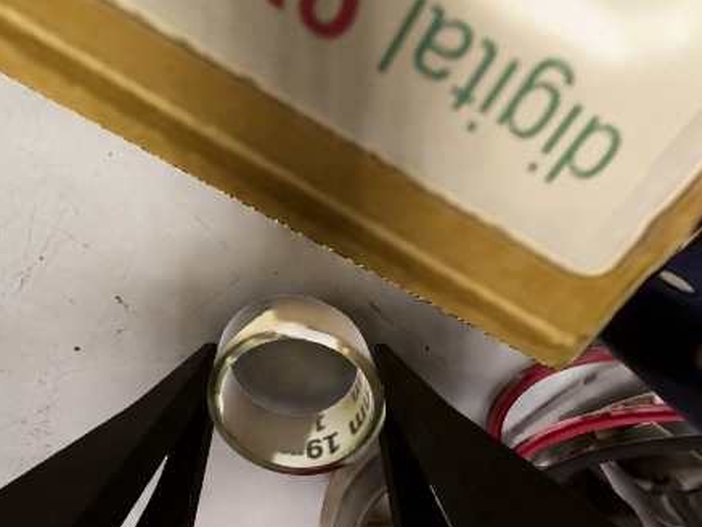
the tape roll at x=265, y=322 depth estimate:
3.5 in
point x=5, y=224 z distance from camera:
3.6 in
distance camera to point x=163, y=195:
3.7 in
